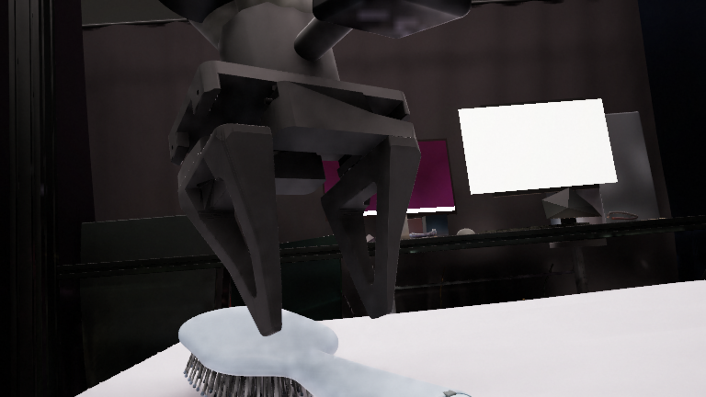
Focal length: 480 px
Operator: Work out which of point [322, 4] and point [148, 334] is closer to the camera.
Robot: Point [322, 4]
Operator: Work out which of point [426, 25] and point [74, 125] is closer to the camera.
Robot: Point [426, 25]
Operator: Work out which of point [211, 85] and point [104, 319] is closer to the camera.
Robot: Point [211, 85]
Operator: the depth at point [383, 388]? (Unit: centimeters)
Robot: 15.9cm
